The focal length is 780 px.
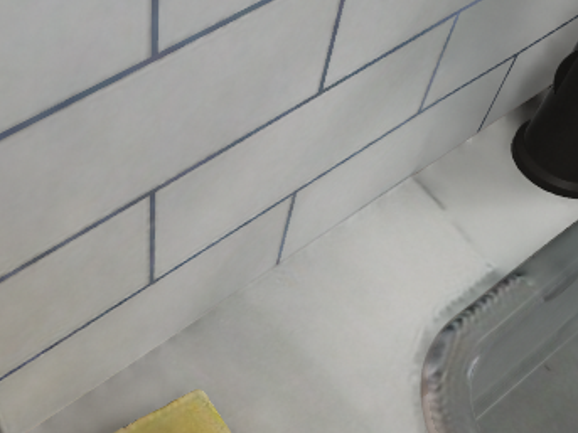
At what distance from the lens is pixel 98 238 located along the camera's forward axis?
0.536 feet

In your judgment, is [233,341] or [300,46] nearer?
[300,46]

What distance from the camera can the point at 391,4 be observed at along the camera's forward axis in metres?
0.188

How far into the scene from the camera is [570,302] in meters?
0.294

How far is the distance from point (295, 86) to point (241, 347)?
0.277 ft

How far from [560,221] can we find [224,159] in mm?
143

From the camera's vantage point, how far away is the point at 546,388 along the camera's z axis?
0.312 meters

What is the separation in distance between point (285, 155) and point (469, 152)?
11.2cm

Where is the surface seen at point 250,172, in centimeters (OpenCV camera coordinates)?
(-1.0, -1.1, 19.4)

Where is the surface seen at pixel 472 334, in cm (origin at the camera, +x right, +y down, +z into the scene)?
(5.3, 3.5, 23.9)

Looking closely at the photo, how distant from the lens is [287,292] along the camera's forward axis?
244mm

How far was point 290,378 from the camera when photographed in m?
0.226

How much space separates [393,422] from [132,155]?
0.379 ft

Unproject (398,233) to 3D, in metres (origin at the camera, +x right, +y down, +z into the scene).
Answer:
(0.035, 0.006, 0.265)

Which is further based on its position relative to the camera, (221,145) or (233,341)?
(233,341)

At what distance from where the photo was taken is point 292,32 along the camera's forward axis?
0.165 m

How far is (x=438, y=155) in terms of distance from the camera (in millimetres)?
287

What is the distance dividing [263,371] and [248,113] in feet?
0.278

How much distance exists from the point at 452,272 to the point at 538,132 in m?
0.060

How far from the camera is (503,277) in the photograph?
0.260 metres
